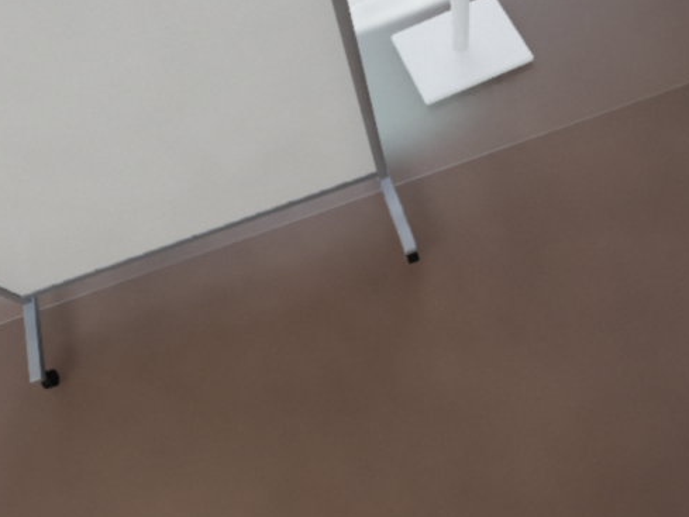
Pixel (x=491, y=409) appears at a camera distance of 1.9 m.
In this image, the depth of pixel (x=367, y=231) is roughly 2.1 m.
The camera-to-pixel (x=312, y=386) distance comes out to 2.0 m.
